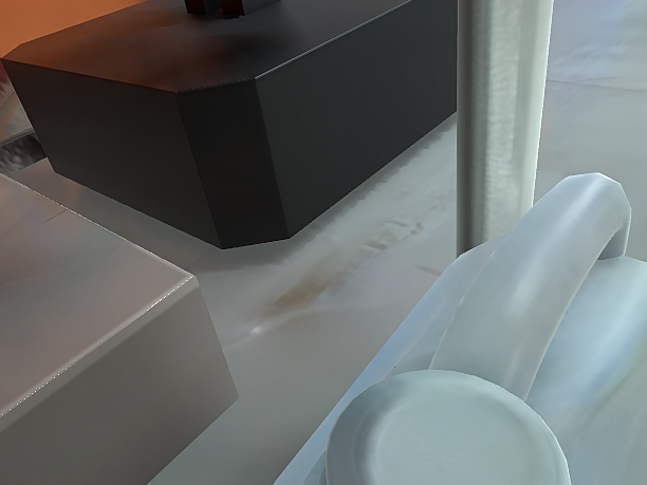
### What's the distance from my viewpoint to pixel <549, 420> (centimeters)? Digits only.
13.8

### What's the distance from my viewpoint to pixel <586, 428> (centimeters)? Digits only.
14.3

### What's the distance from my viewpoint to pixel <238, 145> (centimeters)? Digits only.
60.5

